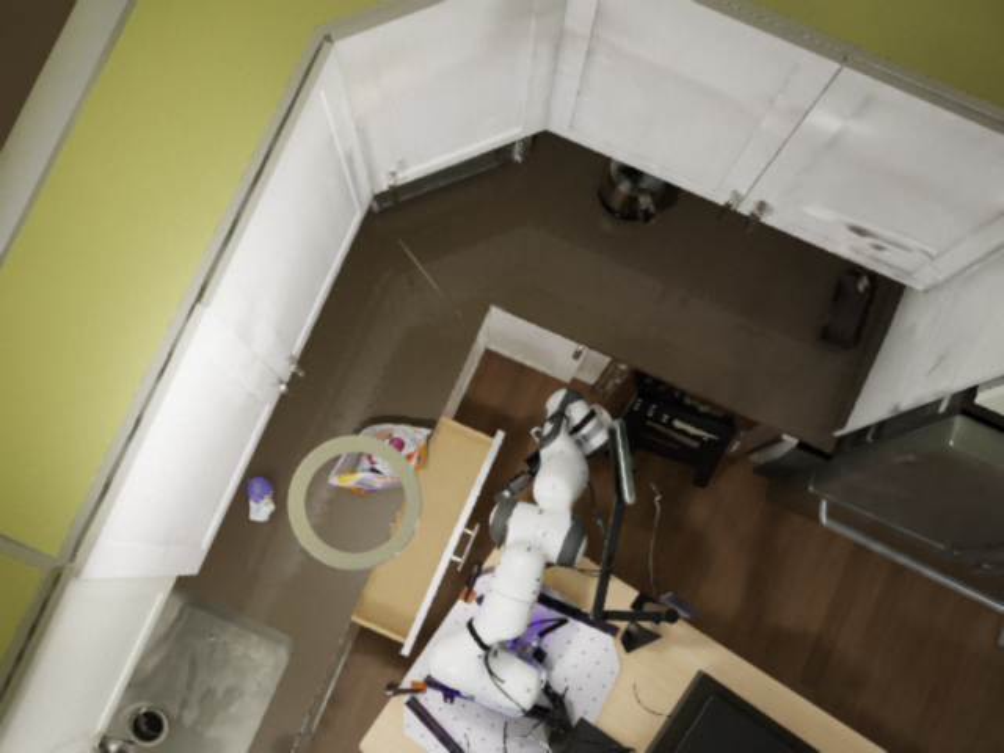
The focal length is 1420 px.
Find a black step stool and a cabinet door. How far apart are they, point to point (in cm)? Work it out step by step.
Black step stool: at (675, 433), depth ≈ 410.7 cm
Cabinet door: at (218, 443), depth ≈ 270.3 cm
Offset in the image plane ≈ 104.5 cm
Depth offset = 410.7 - 270.3 = 140.4 cm
Straight-line distance = √(offset in the image plane² + depth offset²) = √(104.5² + 140.4²) = 175.0 cm
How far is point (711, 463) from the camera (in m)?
4.215
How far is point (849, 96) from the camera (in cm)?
232.6
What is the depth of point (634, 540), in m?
4.388
